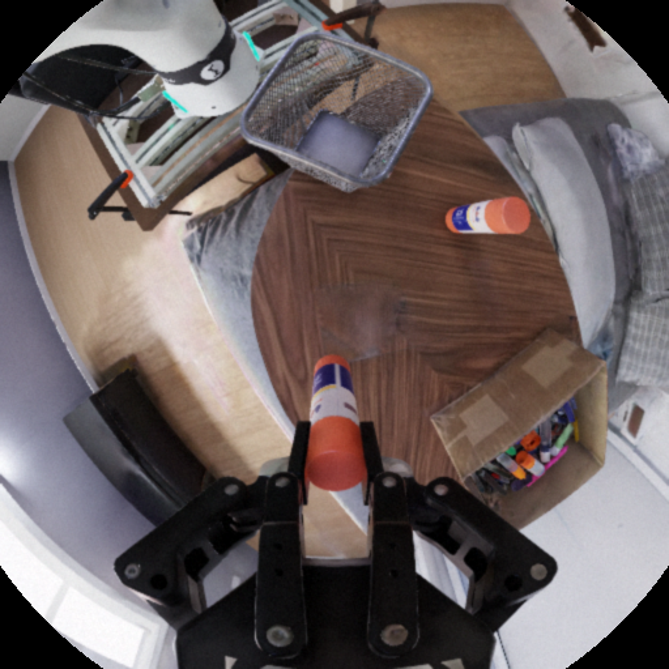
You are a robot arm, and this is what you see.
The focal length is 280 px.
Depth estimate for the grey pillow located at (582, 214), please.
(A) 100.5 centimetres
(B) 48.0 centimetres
(B)
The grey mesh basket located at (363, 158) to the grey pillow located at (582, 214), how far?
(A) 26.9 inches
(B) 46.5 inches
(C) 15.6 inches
(A)
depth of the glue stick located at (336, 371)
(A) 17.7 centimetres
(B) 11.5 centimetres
(A)
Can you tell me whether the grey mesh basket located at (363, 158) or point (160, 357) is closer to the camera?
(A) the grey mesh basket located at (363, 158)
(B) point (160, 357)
(A)
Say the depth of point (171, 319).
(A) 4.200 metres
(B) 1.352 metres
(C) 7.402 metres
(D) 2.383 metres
(B)
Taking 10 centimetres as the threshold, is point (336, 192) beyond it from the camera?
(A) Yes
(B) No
(A)
